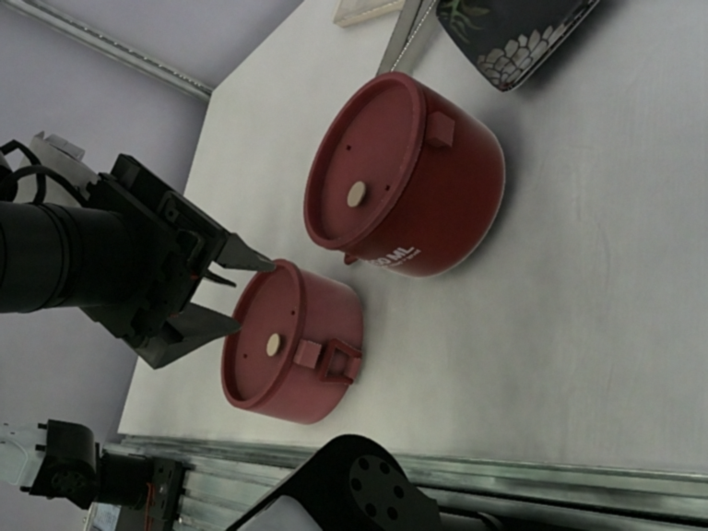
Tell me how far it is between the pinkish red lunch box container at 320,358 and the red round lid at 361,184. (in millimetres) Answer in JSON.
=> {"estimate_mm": 166}
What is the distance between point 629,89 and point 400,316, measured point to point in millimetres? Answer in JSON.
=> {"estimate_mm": 251}
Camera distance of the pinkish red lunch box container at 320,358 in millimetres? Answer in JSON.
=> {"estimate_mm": 561}
